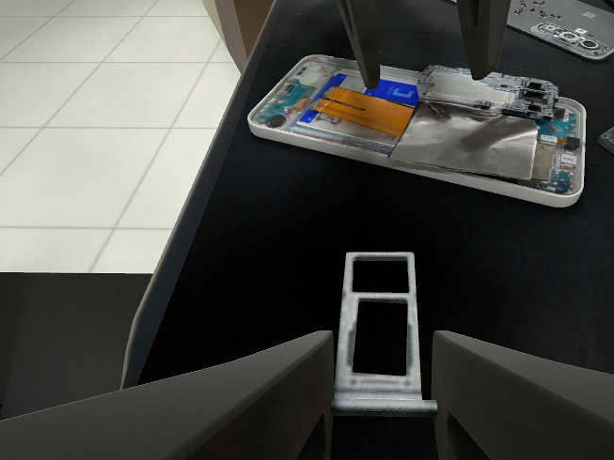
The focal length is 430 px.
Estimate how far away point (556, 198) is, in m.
0.179
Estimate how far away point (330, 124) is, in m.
0.215
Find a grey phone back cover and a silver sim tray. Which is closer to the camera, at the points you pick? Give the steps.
Grey phone back cover: at (590, 25), depth ≈ 29.5 cm
Silver sim tray: at (392, 403), depth ≈ 7.1 cm
Depths: 7.1 < 29.5
Closer to the camera: silver sim tray
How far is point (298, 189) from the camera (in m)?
0.194
